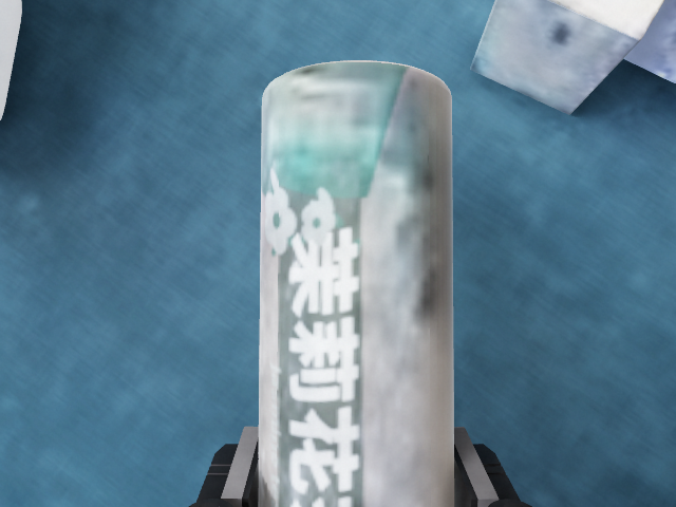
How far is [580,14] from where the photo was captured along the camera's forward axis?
0.199 m

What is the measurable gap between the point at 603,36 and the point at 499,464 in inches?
5.81

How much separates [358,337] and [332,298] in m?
0.011

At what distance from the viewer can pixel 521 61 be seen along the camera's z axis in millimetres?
245

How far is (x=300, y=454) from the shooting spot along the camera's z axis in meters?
0.139

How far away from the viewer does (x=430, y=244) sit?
0.473ft

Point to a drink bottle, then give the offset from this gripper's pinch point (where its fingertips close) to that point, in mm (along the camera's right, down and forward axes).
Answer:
(360, 244), offset (0, -63, -37)

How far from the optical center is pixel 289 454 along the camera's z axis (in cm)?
14.1

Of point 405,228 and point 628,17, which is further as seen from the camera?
point 628,17

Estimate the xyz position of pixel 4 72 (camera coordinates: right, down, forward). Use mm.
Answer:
(-155, -84, 273)

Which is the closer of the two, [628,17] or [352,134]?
[352,134]

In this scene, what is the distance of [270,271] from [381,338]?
0.109ft

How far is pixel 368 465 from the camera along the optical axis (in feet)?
0.443

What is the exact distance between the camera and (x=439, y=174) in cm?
14.8

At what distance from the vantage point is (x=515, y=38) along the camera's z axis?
0.758 feet

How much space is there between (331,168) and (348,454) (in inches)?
2.62

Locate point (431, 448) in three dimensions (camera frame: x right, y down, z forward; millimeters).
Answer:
(23, 47, 142)
